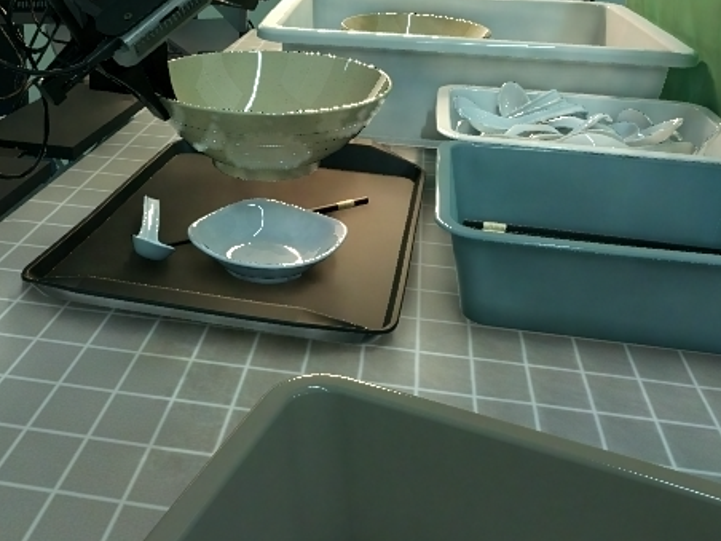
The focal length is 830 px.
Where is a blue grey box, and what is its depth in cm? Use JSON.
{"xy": [675, 299], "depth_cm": 60.2}
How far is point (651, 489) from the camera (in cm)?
36.0
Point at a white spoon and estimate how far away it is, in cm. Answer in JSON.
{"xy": [142, 240], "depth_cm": 67.5}
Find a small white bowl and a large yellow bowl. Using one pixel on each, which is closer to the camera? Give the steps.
Small white bowl: at (244, 225), depth ≈ 76.0 cm
Large yellow bowl: at (249, 141), depth ≈ 65.8 cm
Depths: 65.8 < 76.0
Closer: large yellow bowl
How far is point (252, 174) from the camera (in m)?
0.72
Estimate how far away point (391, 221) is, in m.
0.83
